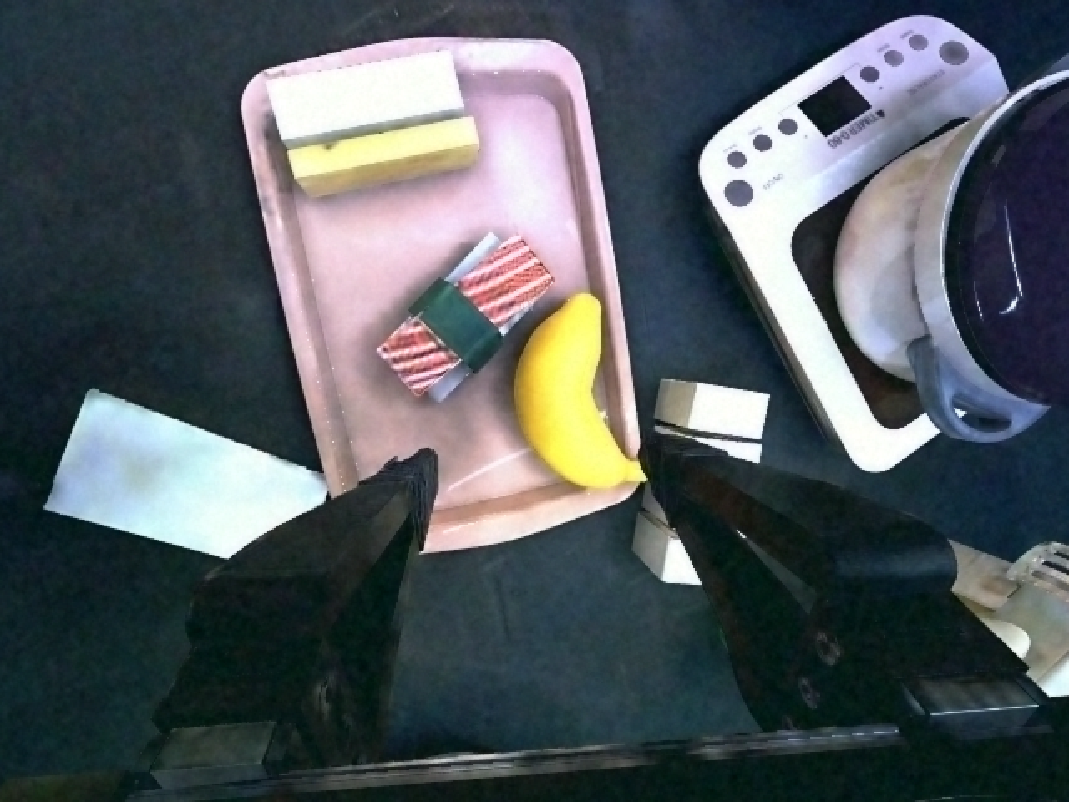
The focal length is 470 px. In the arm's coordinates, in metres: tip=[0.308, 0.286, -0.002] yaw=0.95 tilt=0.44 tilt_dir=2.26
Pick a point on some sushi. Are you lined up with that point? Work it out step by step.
Sushi: pixel (488, 274)
Spot straight below the gripper: (505, 417)
Gap right in the picture ~ -0.007 m
Gap up in the picture ~ 0.064 m
Picture right, in the arm's axes = (cos(yaw), sin(yaw)) = (cos(0.95), sin(0.95)) = (0.582, 0.813)
Picture up, in the arm's axes = (-sin(yaw), cos(yaw)) = (-0.813, 0.582)
Move = gap right * picture right + gap up * picture up = -0.007 * (0.582, 0.813) + 0.064 * (-0.813, 0.582) = (-0.056, 0.032) m
Goal = tip + move = (0.308, 0.286) + (-0.056, 0.032) = (0.252, 0.318) m
Length of the move = sqrt((-0.056)**2 + 0.032**2) = 0.064 m
Lined up (within 0.02 m)? 0.064 >= 0.02, so no
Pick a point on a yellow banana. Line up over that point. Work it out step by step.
Yellow banana: pixel (568, 380)
Spot straight below the gripper: (505, 417)
Gap right in the picture ~ 0.025 m
Gap up in the picture ~ 0.018 m
Picture right, in the arm's axes = (cos(yaw), sin(yaw)) = (cos(0.95), sin(0.95)) = (0.582, 0.813)
Picture up, in the arm's axes = (-sin(yaw), cos(yaw)) = (-0.813, 0.582)
Move = gap right * picture right + gap up * picture up = 0.025 * (0.582, 0.813) + 0.018 * (-0.813, 0.582) = (0.000, 0.031) m
Goal = tip + move = (0.308, 0.286) + (0.000, 0.031) = (0.308, 0.317) m
Length of the move = sqrt(0.000**2 + 0.031**2) = 0.031 m
Already lined up (within 0.02 m)? 0.031 >= 0.02, so no
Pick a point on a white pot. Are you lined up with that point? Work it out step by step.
White pot: pixel (867, 274)
Spot straight below the gripper: (505, 417)
Gap right in the picture ~ 0.145 m
Gap up in the picture ~ 0.055 m
Picture right, in the arm's axes = (cos(yaw), sin(yaw)) = (cos(0.95), sin(0.95)) = (0.582, 0.813)
Picture up, in the arm's axes = (-sin(yaw), cos(yaw)) = (-0.813, 0.582)
Move = gap right * picture right + gap up * picture up = 0.145 * (0.582, 0.813) + 0.055 * (-0.813, 0.582) = (0.040, 0.150) m
Goal = tip + move = (0.308, 0.286) + (0.040, 0.150) = (0.348, 0.436) m
Length of the move = sqrt(0.040**2 + 0.150**2) = 0.155 m
Lined up (within 0.02 m)? 0.155 >= 0.02, so no
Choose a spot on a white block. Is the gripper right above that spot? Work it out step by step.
White block: pixel (747, 418)
Spot straight below the gripper: (505, 417)
Gap right in the picture ~ 0.107 m
Gap up in the picture ~ -0.005 m
Picture right, in the arm's axes = (cos(yaw), sin(yaw)) = (cos(0.95), sin(0.95)) = (0.582, 0.813)
Picture up, in the arm's axes = (-sin(yaw), cos(yaw)) = (-0.813, 0.582)
Move = gap right * picture right + gap up * picture up = 0.107 * (0.582, 0.813) + (-0.005) * (-0.813, 0.582) = (0.066, 0.084) m
Goal = tip + move = (0.308, 0.286) + (0.066, 0.084) = (0.374, 0.370) m
Length of the move = sqrt(0.066**2 + 0.084**2) = 0.107 m
Lined up (within 0.02 m)? 0.107 >= 0.02, so no
